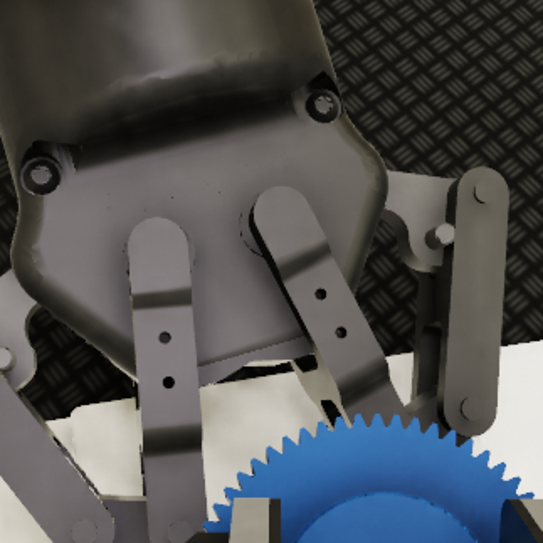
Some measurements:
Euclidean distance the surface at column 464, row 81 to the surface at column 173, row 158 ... 16.3 centimeters
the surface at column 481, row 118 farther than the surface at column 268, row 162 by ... 12.1 centimeters
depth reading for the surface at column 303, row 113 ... 21.6 centimeters
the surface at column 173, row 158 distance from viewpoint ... 21.0 centimeters
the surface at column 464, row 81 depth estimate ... 34.1 centimeters
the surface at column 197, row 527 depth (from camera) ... 19.8 centimeters
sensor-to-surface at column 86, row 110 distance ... 18.9 centimeters
